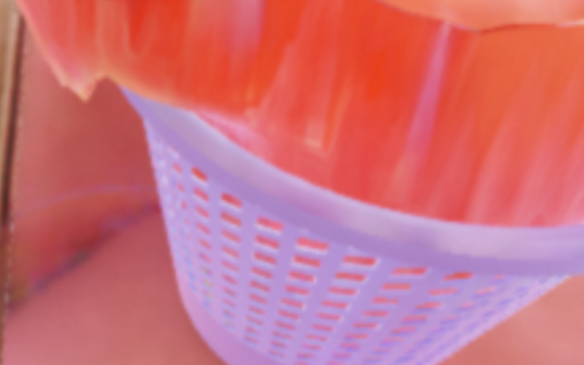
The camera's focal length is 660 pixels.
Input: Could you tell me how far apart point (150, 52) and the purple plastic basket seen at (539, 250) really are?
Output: 12.3cm
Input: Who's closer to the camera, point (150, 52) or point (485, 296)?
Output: Point (150, 52)
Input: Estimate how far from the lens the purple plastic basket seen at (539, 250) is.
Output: 20.9cm
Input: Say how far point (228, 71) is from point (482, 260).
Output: 8.9cm
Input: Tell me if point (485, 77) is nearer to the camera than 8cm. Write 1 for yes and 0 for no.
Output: 0
